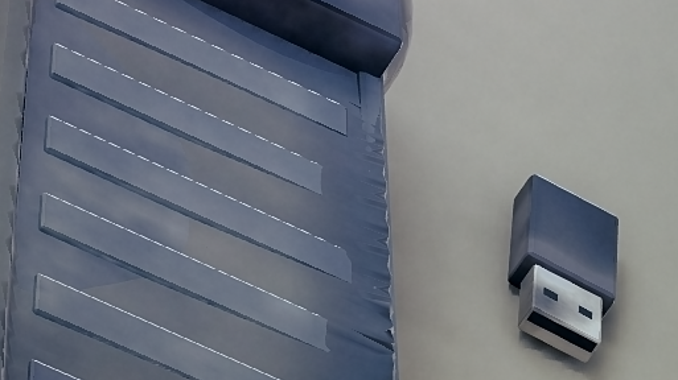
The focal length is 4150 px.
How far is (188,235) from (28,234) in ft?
0.087

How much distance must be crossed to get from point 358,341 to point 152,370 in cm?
3.8

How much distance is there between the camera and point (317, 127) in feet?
1.842

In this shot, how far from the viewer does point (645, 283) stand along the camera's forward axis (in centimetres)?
64.6

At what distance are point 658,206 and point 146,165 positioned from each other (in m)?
0.156

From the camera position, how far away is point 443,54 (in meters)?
0.667

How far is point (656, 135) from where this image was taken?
0.685m

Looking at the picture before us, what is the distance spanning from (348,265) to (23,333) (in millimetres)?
63

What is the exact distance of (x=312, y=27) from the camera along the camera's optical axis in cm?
57.5

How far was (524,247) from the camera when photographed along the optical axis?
622 millimetres

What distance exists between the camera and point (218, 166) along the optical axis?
541 millimetres

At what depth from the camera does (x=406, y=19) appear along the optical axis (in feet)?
1.951

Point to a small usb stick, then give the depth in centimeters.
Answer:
(572,288), 62.0 centimeters

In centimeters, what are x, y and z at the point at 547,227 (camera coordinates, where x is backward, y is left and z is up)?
(-62.8, -3.2, -0.6)

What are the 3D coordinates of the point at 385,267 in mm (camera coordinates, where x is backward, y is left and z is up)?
(-541, -6, -10)
